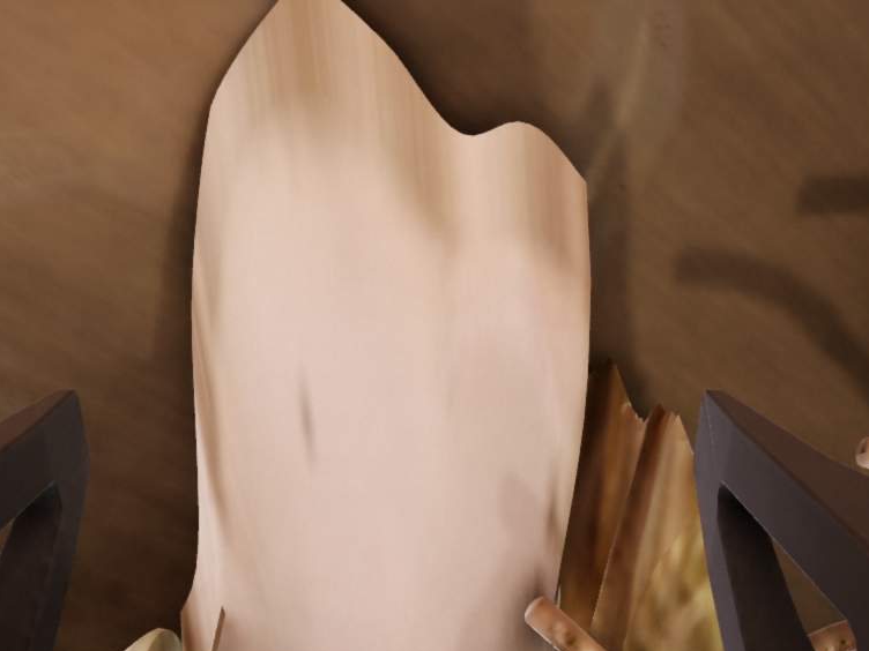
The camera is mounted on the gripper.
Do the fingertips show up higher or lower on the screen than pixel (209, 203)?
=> In the picture, the fingertips appear lower than pixel (209, 203).
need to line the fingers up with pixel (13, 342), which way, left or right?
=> Easy: left.
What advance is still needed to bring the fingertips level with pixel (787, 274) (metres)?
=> About 0.086 metres, forward only.
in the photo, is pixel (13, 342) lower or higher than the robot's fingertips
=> Pixel (13, 342) is higher in the photo.
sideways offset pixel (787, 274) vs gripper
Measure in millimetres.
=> Something like 83 millimetres right.
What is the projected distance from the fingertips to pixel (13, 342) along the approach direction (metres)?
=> 0.045 metres.
